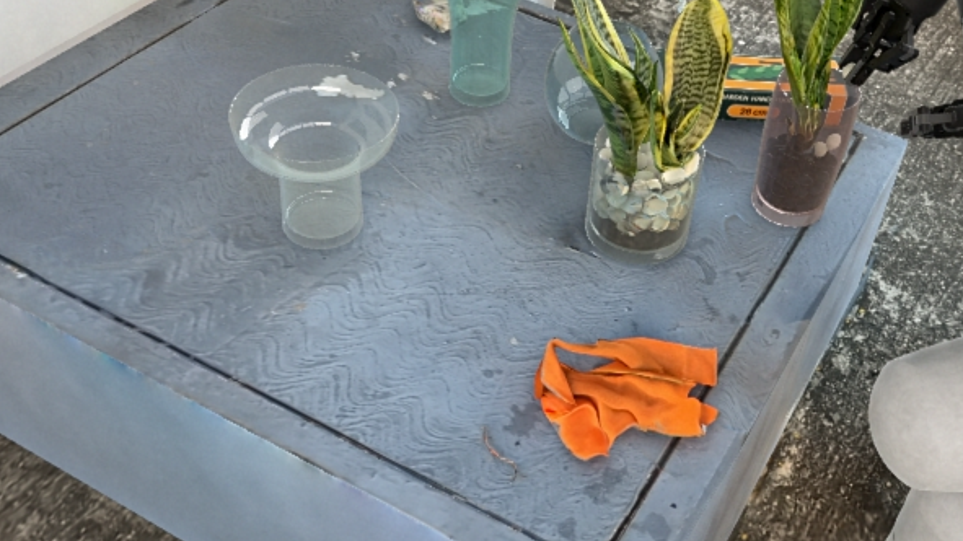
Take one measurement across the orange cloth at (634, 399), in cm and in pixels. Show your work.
Real size: about 16.7 cm
Edge pixels: (541, 399), (697, 399)
Size in the image = 697 - 541 = 156 px
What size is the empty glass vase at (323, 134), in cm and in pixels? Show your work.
Real size: about 18.3 cm
Edge pixels: (286, 67), (361, 203)
Size in the image = sqrt((361 - 286)^2 + (203 - 67)^2) = 155 px
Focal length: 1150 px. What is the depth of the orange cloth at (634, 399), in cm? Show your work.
Depth = focal length * real size / size in the image = 1150 * 16.7 / 156 = 123.1 cm
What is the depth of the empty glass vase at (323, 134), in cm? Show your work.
Depth = focal length * real size / size in the image = 1150 * 18.3 / 155 = 135.8 cm
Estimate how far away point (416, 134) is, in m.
1.57
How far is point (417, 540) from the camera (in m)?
1.13
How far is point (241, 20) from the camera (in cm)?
173.5
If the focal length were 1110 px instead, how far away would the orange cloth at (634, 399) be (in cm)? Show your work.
Depth = focal length * real size / size in the image = 1110 * 16.7 / 156 = 118.8 cm
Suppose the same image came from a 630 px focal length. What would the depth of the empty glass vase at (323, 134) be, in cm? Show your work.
Depth = focal length * real size / size in the image = 630 * 18.3 / 155 = 74.4 cm
